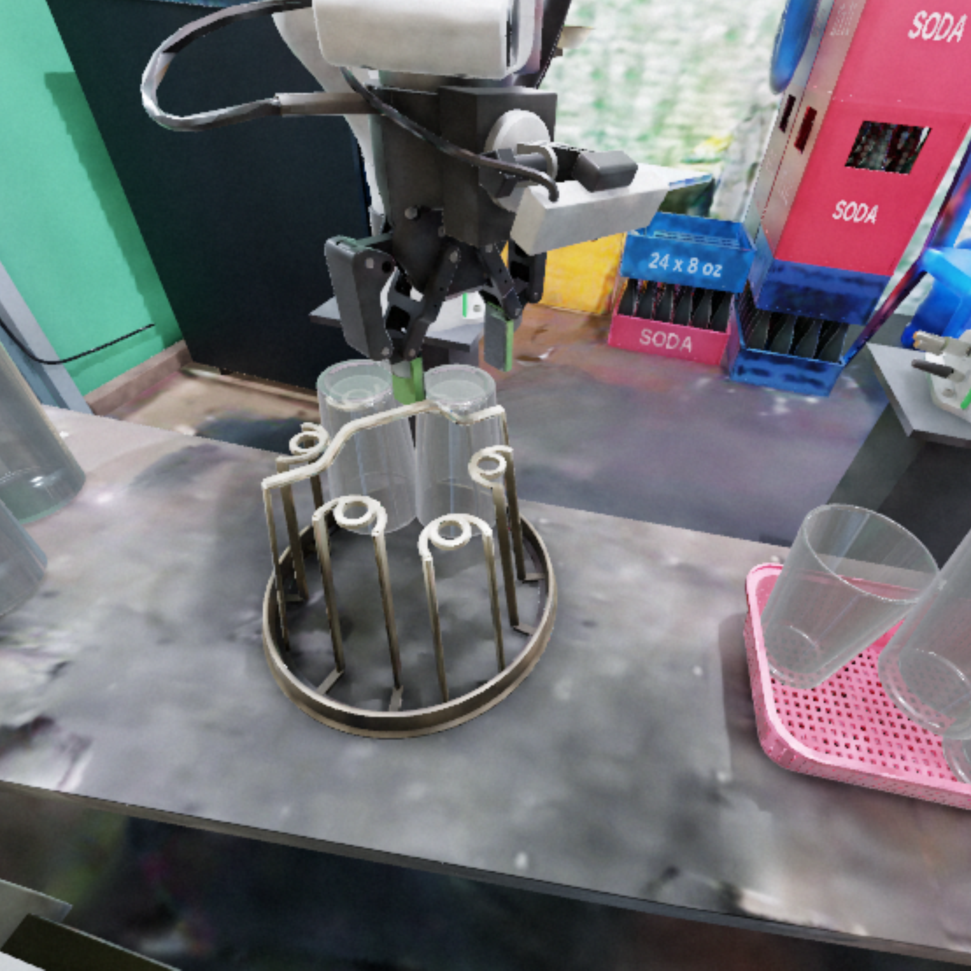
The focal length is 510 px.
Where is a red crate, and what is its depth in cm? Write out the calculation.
Position in the image: (831, 219)
Edge pixels: (778, 172), (934, 196)
Size in pixels = √((934 - 778)² + (196 - 172)²) = 158 px
Physical size ≈ 43.3 cm
Depth = focal length × physical size / size in pixels = 510 × 43.3 / 158 = 139.8 cm
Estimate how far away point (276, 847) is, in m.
0.655
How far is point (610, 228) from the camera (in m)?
0.223
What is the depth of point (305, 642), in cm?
35.9
